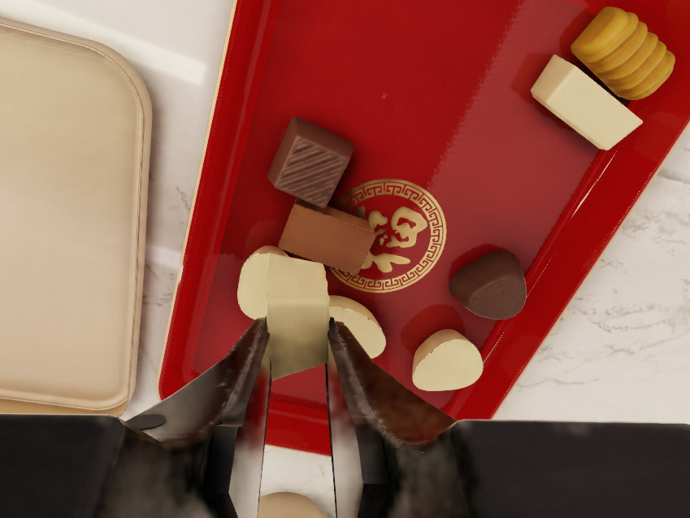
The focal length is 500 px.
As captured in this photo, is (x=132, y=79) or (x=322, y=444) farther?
(x=322, y=444)

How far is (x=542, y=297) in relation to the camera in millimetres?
237

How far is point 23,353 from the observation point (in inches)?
9.43

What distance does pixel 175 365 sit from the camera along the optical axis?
0.781 feet

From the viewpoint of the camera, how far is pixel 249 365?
0.345 ft

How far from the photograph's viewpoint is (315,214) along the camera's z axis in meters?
0.199

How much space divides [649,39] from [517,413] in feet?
0.646

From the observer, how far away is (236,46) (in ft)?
0.552

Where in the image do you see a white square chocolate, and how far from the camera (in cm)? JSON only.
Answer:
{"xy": [307, 315], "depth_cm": 13.2}

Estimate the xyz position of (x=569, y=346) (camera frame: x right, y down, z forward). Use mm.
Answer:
(118, 46, 267)

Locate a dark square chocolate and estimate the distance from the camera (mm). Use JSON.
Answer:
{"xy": [308, 163], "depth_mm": 188}

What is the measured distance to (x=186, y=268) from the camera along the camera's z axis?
0.202m

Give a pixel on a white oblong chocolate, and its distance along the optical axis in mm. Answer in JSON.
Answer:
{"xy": [561, 84], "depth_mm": 180}

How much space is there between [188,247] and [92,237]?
5.2 cm

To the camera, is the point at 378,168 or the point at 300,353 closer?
the point at 300,353

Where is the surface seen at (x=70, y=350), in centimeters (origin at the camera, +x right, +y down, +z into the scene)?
(-13.8, 4.6, 24.1)

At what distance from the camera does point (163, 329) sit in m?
0.241

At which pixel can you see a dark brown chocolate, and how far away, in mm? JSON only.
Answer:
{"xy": [478, 286], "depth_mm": 223}

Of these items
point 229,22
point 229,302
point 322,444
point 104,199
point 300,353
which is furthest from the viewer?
point 322,444

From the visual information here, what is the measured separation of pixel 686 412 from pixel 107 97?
346 mm

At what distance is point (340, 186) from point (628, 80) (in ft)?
0.363

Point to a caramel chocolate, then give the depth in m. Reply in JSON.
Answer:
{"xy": [621, 54], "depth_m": 0.179}
